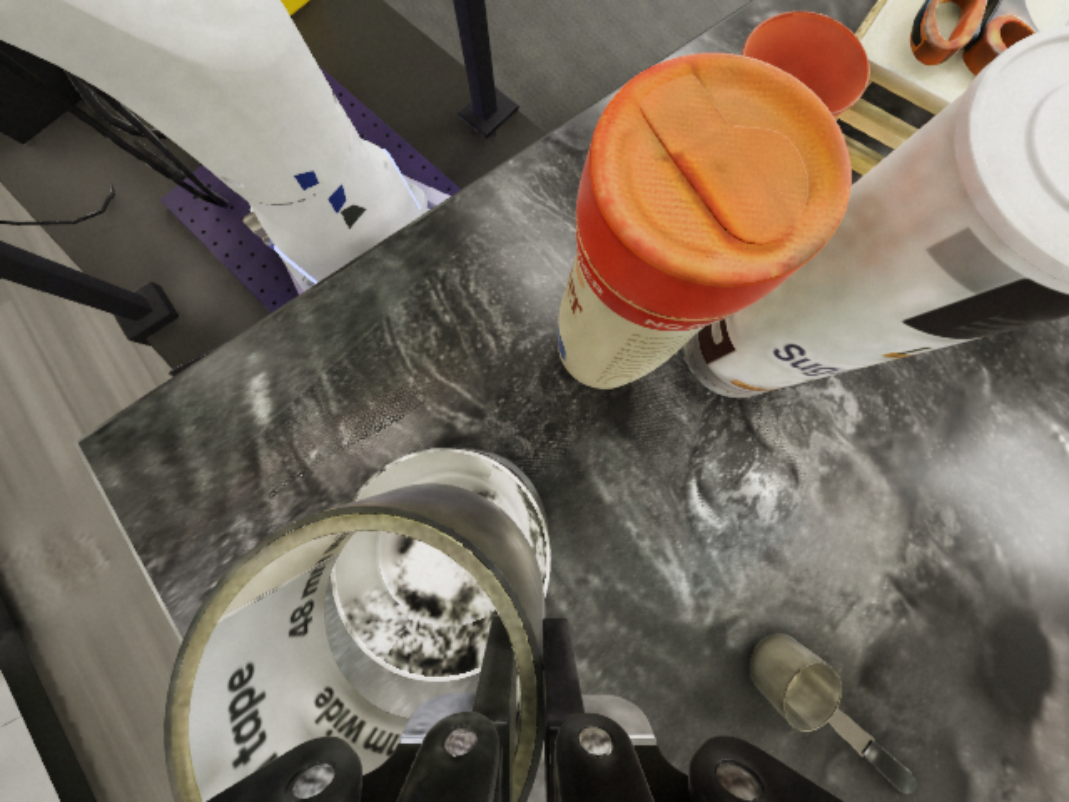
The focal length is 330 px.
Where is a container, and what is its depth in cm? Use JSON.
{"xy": [694, 251], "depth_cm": 8.8}
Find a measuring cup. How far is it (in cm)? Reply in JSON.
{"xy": [805, 695], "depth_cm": 21.2}
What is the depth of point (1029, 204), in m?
0.086
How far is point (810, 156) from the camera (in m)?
0.093
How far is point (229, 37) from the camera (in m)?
0.178
